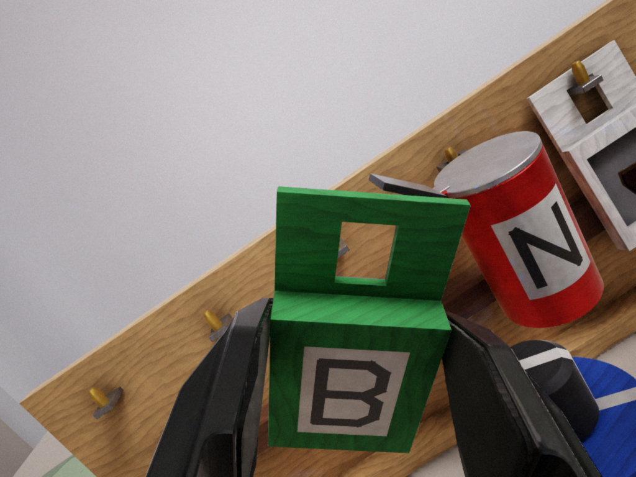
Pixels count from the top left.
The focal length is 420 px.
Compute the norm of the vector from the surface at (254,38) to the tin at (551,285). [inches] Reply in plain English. The distance separating the surface at (254,38) and the tin at (551,285) is roughly 52.9 in.
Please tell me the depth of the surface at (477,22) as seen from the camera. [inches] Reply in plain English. From where the picture was taken, the surface at (477,22) is about 54.5 in away.
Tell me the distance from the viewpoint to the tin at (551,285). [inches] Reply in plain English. As far as I can tell, the tin at (551,285) is 6.4 in from the camera.
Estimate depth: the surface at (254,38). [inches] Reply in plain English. Relative to the camera, the surface at (254,38) sits at a depth of 51.6 in.
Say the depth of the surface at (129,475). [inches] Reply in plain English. The z-distance from the camera to the surface at (129,475) is 9.0 in.
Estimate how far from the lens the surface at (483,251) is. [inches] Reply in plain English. The z-distance from the camera to the surface at (483,251) is 6.6 in.
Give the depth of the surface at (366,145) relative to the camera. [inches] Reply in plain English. The surface at (366,145) lies at roughly 56.2 in from the camera.
